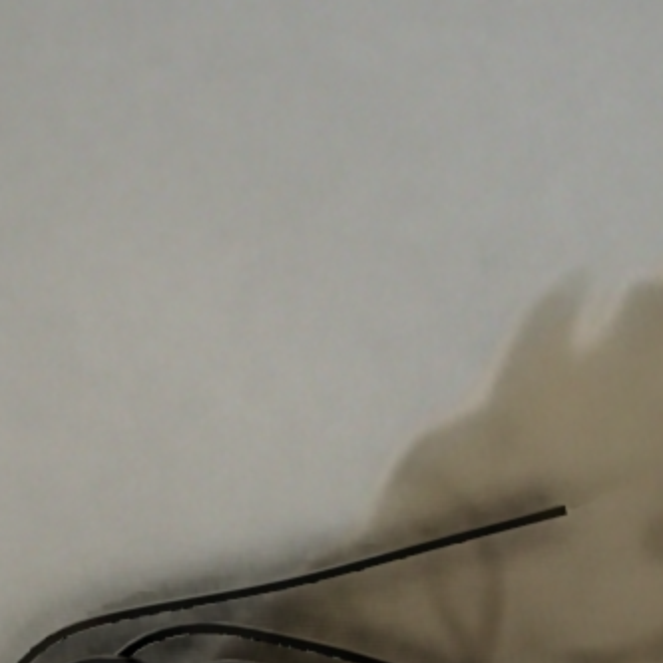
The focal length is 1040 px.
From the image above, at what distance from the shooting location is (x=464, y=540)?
0.642ft

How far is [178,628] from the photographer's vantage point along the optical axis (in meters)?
0.188

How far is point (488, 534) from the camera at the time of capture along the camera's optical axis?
0.196 metres

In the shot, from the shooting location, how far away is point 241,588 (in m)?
0.191

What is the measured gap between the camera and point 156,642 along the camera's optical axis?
0.615 ft

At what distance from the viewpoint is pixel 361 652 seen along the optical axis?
193mm

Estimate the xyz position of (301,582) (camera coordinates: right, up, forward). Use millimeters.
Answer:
(-5, -47, 191)

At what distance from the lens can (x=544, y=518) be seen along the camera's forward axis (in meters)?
0.198

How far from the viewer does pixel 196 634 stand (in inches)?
7.42

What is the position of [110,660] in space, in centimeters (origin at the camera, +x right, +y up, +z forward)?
(-4.0, -6.0, 18.3)

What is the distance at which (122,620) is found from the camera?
7.37 inches
